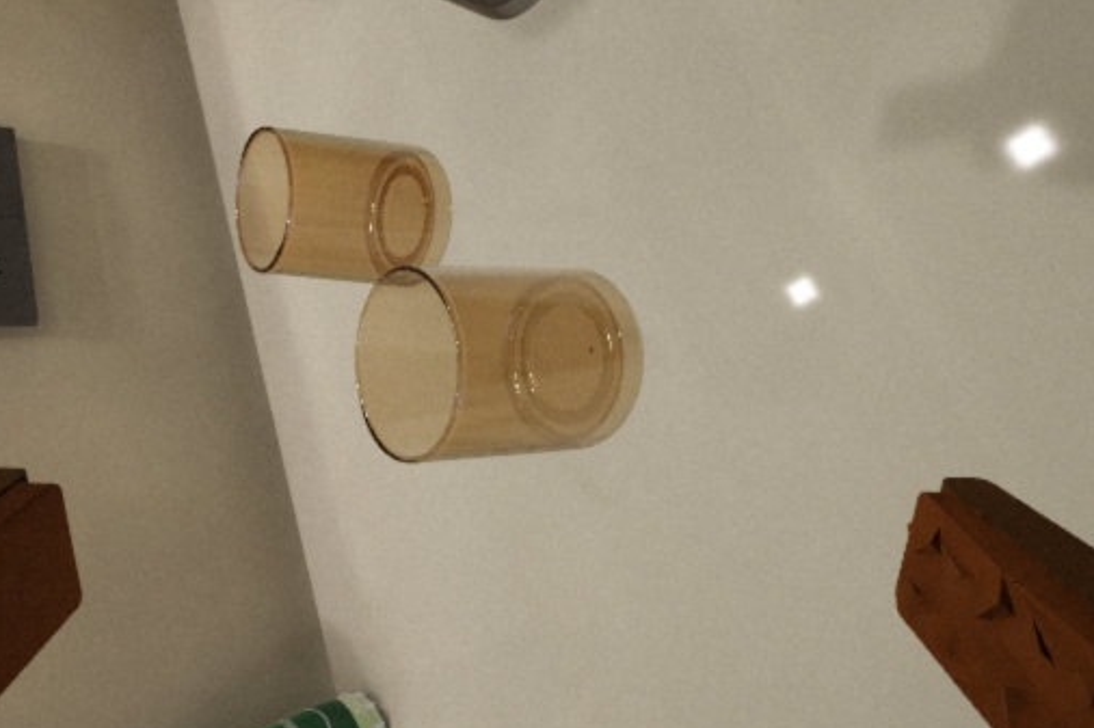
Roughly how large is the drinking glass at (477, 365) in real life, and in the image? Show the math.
Physical size ≈ 11.2 cm
Edges: (355, 365), (644, 365)
Apparent size = 644 - 355 = 289 px
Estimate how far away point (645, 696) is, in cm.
29.0
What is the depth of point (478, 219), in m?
0.364
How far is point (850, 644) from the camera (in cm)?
22.6
